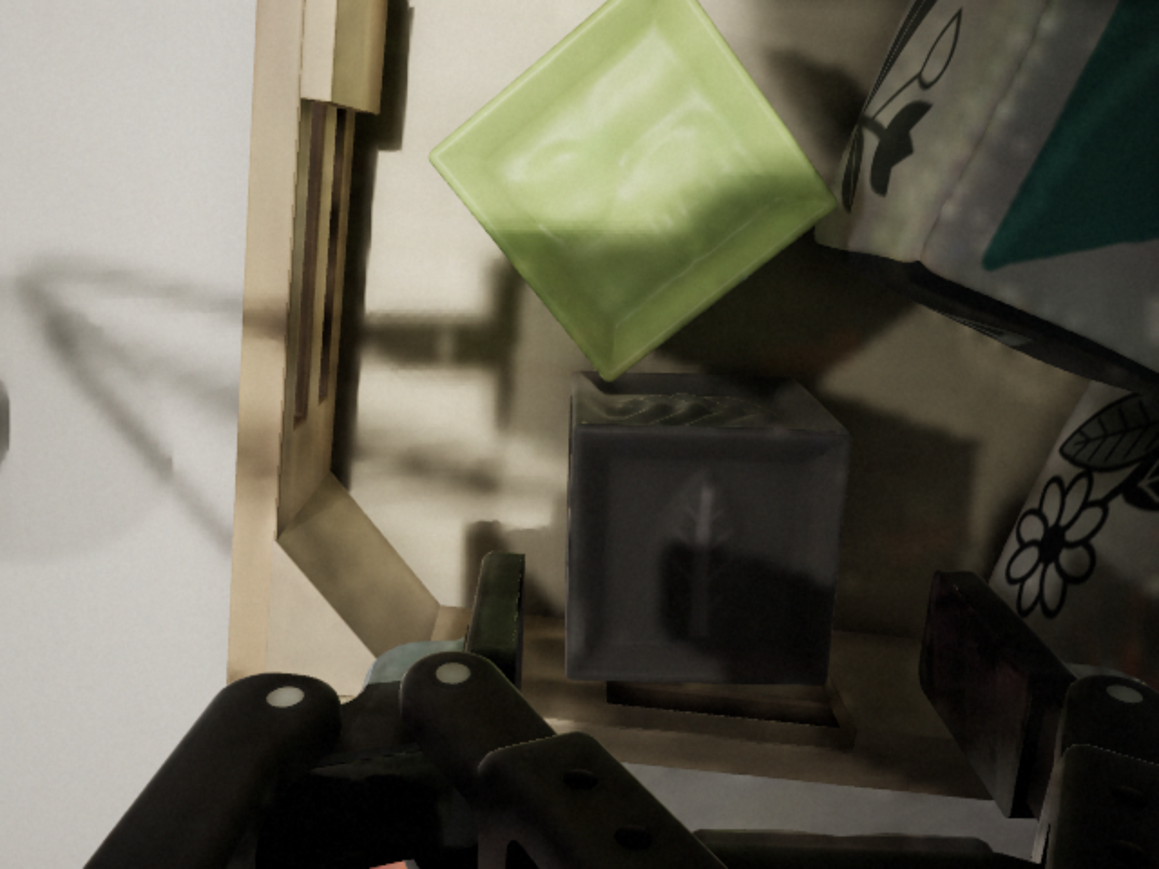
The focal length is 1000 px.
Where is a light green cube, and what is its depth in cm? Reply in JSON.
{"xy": [618, 185], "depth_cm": 18.3}
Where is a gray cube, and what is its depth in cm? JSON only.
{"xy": [707, 491], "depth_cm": 19.7}
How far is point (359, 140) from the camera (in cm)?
22.7
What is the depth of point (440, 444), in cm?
24.6
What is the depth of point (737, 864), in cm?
9.3
